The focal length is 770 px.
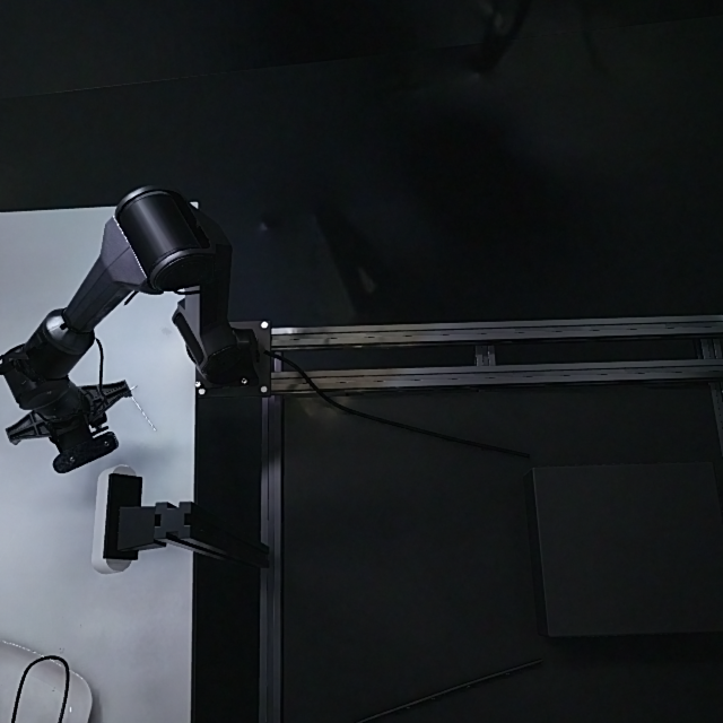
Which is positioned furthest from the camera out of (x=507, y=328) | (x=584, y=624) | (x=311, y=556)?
(x=507, y=328)

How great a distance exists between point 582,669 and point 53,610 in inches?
29.40

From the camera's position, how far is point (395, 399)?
47.30 inches

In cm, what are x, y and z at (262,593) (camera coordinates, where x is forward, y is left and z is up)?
(112.2, 14.4, -33.7)

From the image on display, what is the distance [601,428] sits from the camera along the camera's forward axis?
46.65 inches

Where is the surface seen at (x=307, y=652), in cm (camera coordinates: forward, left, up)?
(109.1, 7.6, -41.1)

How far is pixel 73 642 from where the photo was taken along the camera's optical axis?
1.073m

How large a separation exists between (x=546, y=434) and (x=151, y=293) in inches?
25.92

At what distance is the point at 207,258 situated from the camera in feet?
2.548

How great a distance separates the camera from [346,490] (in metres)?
1.159

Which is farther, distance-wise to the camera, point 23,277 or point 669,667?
point 23,277

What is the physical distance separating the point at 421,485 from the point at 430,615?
186mm

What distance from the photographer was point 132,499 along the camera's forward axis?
2.155 feet

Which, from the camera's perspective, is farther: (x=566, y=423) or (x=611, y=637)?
(x=566, y=423)

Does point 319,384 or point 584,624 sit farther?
point 319,384

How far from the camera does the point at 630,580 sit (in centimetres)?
105.1

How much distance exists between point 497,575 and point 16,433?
0.695 m

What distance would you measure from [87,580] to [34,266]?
514 mm

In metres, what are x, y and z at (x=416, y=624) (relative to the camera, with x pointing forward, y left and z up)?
(1.102, -0.078, -0.375)

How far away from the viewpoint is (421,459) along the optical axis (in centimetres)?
117.3

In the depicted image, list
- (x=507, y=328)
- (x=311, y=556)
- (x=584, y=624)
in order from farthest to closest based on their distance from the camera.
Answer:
(x=507, y=328) > (x=311, y=556) > (x=584, y=624)

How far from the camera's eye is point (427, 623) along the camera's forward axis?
1102mm

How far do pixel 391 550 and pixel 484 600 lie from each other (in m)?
0.150
